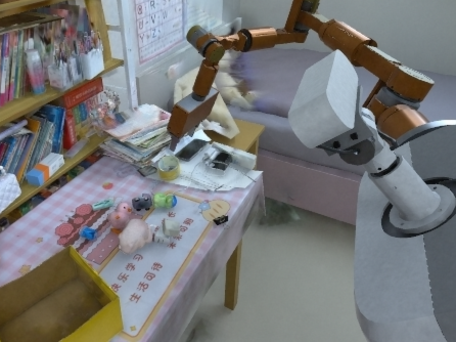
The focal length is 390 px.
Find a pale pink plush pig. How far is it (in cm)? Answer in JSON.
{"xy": [135, 237], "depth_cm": 105.1}
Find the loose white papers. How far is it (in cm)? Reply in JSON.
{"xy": [186, 168], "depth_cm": 139.9}
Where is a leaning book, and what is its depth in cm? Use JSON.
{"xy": [6, 87], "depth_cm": 117.2}
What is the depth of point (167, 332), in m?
0.96
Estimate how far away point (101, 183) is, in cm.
136.1
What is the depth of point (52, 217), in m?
1.22
